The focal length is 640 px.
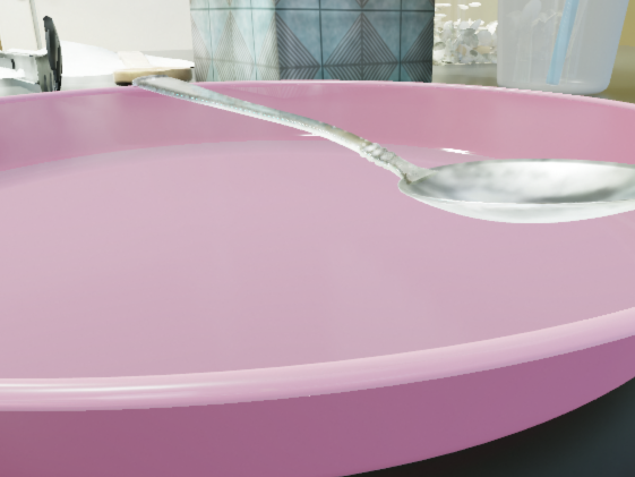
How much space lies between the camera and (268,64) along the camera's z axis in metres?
0.348

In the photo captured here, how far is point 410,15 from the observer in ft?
1.255

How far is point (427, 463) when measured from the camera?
66 mm

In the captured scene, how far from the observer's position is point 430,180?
0.146m

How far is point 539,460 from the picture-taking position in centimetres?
6.6

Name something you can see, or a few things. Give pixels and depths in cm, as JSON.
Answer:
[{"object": "silver spoon", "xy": [461, 186], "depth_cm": 14.5}]

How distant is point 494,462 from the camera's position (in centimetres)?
6.6
